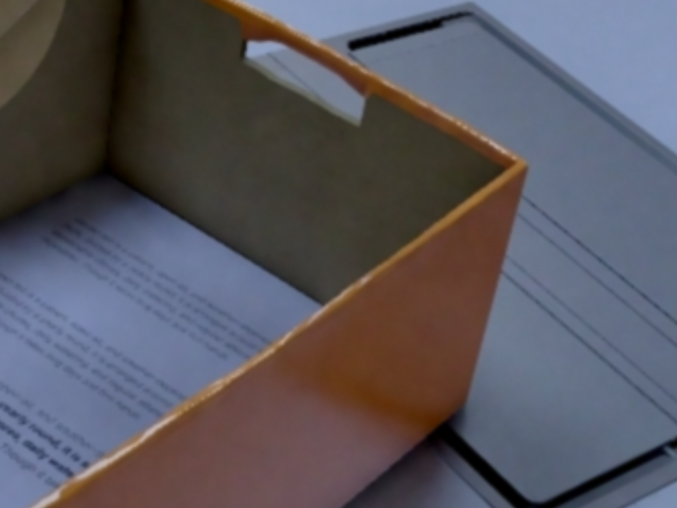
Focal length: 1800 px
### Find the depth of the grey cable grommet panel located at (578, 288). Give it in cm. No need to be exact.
98 cm

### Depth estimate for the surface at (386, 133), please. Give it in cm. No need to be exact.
84 cm

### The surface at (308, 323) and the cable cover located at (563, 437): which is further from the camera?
the cable cover located at (563, 437)

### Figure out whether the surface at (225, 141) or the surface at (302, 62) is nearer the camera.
the surface at (225, 141)

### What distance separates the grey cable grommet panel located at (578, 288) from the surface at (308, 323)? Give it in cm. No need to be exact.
33 cm

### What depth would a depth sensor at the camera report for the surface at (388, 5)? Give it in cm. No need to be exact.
120 cm

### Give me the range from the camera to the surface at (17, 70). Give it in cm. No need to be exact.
37 cm

